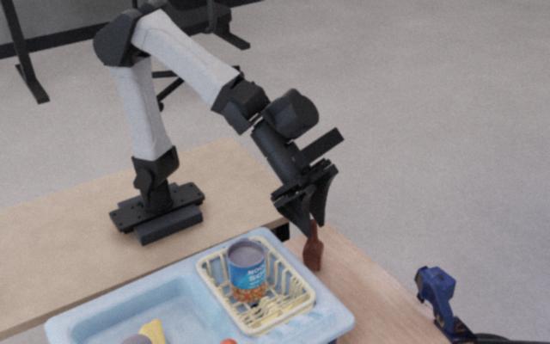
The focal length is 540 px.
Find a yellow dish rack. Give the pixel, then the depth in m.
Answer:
(280, 313), 0.809 m

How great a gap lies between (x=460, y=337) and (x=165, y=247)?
0.589m

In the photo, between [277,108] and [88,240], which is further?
[88,240]

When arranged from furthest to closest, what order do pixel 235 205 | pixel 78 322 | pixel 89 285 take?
pixel 235 205, pixel 89 285, pixel 78 322

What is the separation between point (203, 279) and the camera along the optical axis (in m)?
0.867

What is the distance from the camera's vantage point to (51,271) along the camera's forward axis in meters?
1.059

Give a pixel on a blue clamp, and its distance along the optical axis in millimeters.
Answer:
(439, 289), 853 millimeters

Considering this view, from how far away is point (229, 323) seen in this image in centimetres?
79.7

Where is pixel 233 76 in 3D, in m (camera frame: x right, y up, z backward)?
(-0.070, 0.159, -0.898)

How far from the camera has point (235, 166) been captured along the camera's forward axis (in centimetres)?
134.8

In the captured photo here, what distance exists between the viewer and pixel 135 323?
870mm

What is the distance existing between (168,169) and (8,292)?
0.378 metres

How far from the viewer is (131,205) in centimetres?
116.6

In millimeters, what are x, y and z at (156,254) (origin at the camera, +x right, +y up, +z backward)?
(-239, -168, -1088)

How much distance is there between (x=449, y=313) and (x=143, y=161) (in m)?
0.628

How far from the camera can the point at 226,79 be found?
0.886m

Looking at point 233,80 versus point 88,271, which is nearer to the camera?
point 233,80

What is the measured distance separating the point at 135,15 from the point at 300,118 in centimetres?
31.9

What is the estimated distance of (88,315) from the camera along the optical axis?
0.820 metres
